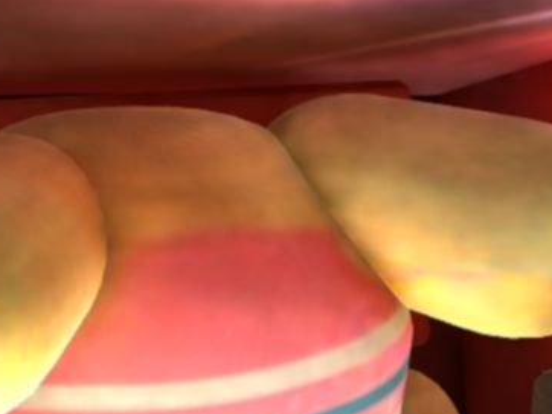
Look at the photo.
Is the camera more than 20 cm away from the spot at pixel (363, 252)?
A) No
B) Yes
A) No

The spot at pixel (256, 63) is how far from the camera?
A) 9 cm
B) 5 cm
C) 16 cm
C) 16 cm

What's the camera depth reading for the spot at pixel (369, 144)?
A) 31 cm
B) 51 cm
C) 11 cm
D) 19 cm
C) 11 cm

What's farther from the viewpoint: the spot at pixel (46, 228) or the spot at pixel (217, 43)?
A) the spot at pixel (46, 228)
B) the spot at pixel (217, 43)
B) the spot at pixel (217, 43)

